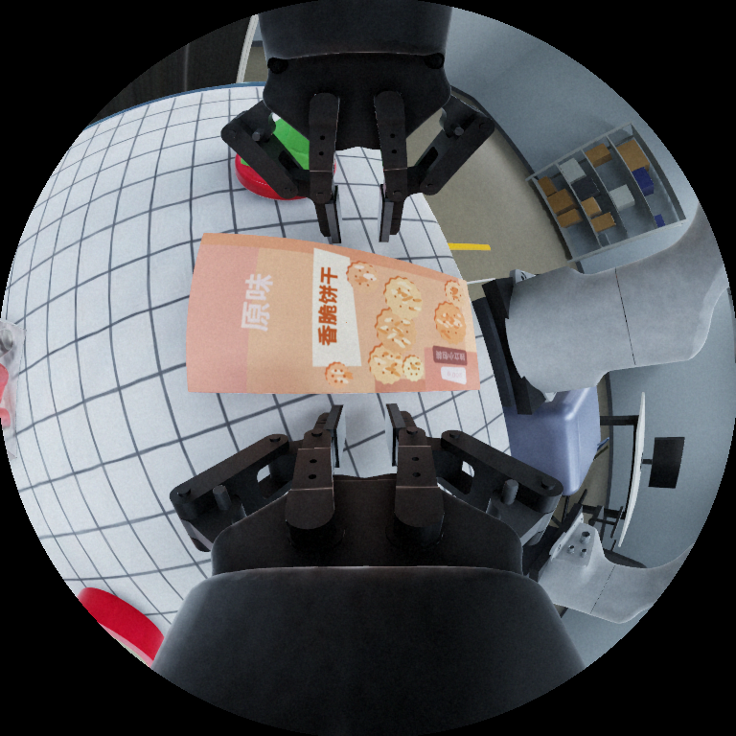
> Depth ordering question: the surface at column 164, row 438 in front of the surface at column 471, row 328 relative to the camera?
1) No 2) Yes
2) Yes
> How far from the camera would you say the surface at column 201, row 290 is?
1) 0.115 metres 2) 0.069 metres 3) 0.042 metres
1) 0.115 metres
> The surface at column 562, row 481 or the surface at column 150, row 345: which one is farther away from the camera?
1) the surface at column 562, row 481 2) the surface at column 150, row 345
1) the surface at column 562, row 481
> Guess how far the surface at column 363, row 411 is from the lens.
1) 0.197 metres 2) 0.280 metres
1) 0.197 metres
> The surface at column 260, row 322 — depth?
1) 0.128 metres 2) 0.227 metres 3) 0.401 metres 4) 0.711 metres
1) 0.128 metres
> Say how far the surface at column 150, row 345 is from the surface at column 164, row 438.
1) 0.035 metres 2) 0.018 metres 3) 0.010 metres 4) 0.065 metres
4) 0.065 metres
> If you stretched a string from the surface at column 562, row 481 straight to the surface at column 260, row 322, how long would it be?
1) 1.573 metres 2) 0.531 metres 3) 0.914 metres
2) 0.531 metres
